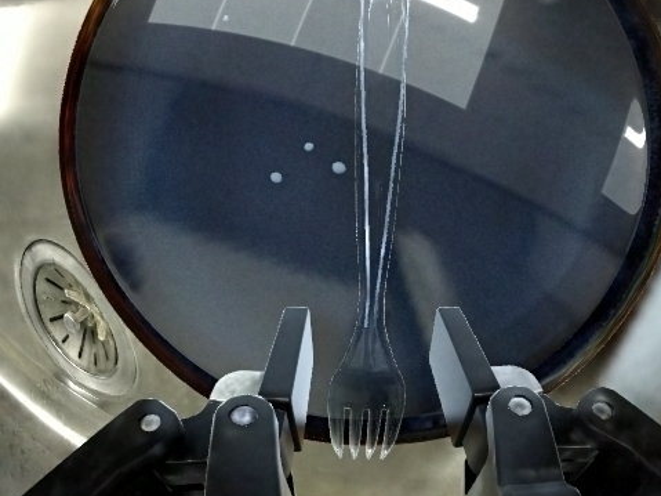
lateral delta fingertips to the spot at 68,361 Answer: Left 0.217m.
how far ahead of the gripper tips is the spot at 68,245 along its axis Answer: 0.030m.
How far from the tips of my gripper is the spot at 316,470? Answer: 0.135m.
Left or right: which way must the jaws travel to line up with the spot at 68,245? Answer: Left.
Report the distance the spot at 68,361 lies ahead of the fingertips along the gripper's heading. Answer: 0.032m.
To point my fingers straight at the spot at 68,361, up or down in my image? Answer: Down.
